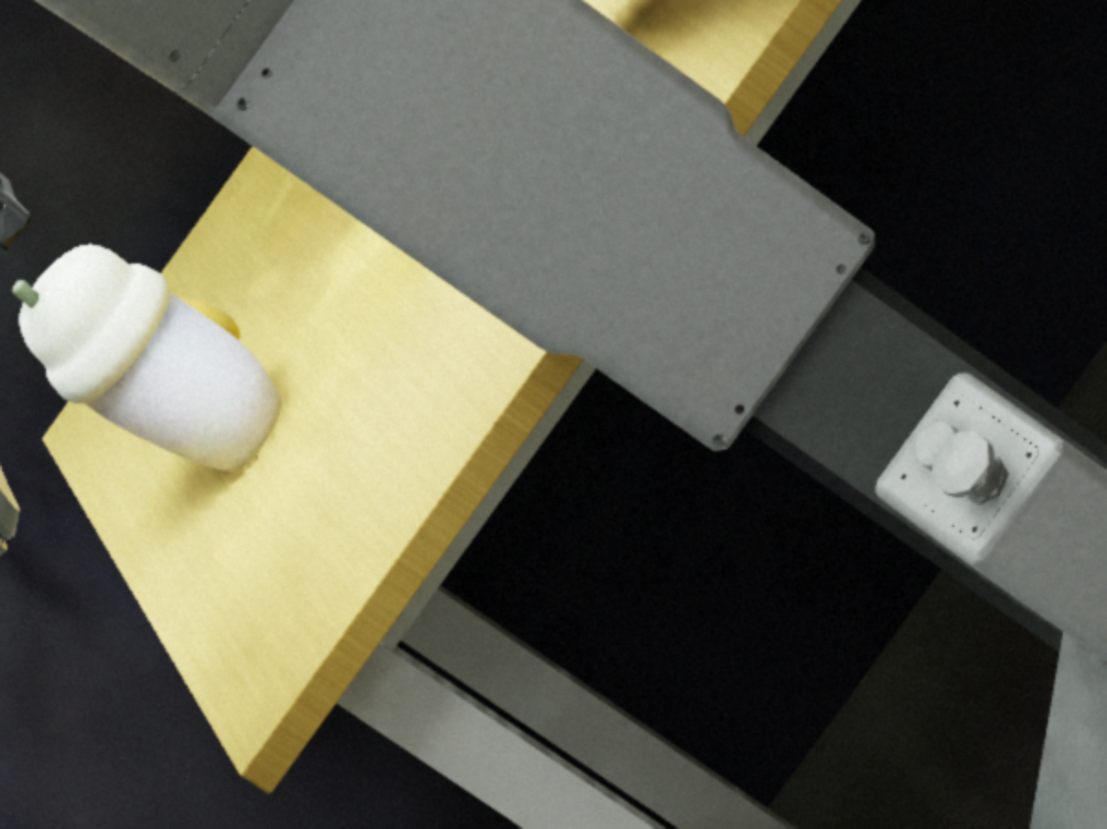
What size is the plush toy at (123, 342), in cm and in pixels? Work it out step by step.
True size ≈ 21.0 cm
Edge pixels: (15, 285), (275, 422)
Size in pixels = √((275 - 15)² + (422 - 285)²) = 294 px
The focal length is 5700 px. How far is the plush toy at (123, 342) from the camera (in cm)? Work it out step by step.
Distance from the camera = focal length × true size / size in pixels = 5700 × 21.0 / 294 = 407.1 cm
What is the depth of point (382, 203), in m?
3.398
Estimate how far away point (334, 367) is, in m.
4.034
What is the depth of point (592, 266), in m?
3.430
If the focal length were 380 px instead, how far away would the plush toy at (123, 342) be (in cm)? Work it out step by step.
Distance from the camera = focal length × true size / size in pixels = 380 × 21.0 / 294 = 27.1 cm
